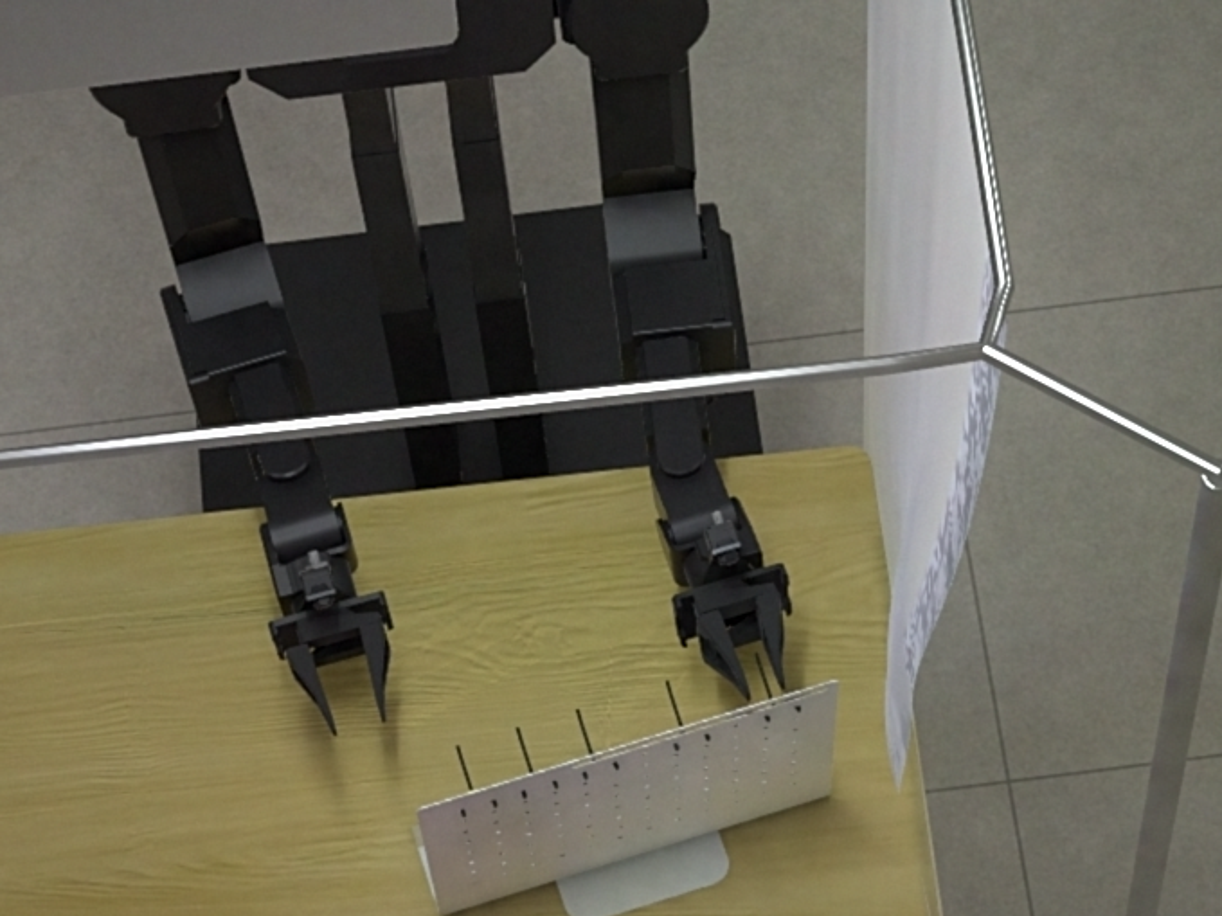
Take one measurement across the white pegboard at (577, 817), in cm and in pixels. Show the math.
Real size ≈ 36.0 cm
Opposite edges: (424, 865), (835, 737)
Size in the image = √((835 − 424)² + (865 − 737)²) = 430 px
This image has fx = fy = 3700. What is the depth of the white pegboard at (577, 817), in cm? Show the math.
Depth = focal length × real size ÷ size in the image = 3700 × 36.0 ÷ 430 = 309.8 cm
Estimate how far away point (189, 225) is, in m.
3.23
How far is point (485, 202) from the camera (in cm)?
350.8
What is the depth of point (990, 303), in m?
2.15
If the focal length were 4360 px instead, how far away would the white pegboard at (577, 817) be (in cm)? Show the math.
Depth = focal length × real size ÷ size in the image = 4360 × 36.0 ÷ 430 = 365.0 cm
